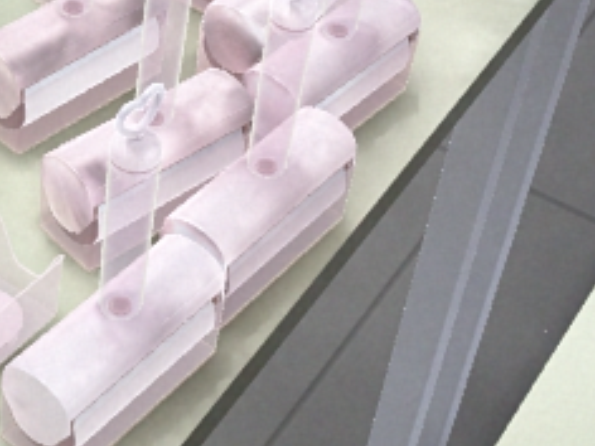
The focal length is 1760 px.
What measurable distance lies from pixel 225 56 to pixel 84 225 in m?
0.16

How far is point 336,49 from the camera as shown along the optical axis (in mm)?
944

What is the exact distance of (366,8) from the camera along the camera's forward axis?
97.0 centimetres

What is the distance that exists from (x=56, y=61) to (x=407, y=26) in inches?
7.81

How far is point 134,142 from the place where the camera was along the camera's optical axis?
2.338ft

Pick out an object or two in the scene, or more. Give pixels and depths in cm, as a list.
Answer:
- pink cylinder [364, 76]: 95.8 cm

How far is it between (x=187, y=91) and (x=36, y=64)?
0.267ft

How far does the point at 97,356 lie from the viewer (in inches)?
30.40

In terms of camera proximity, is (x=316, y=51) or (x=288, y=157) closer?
(x=288, y=157)

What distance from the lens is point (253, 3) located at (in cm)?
96.0

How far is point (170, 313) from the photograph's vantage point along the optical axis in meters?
0.80

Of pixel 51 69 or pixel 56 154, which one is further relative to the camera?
pixel 51 69

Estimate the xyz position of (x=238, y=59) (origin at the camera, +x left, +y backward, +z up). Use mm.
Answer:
(33, -976, 91)

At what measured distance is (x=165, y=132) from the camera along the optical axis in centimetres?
88.0

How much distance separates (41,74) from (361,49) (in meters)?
0.17

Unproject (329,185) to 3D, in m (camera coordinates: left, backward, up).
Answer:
(-0.016, -0.903, 0.019)

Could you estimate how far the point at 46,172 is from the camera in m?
0.87
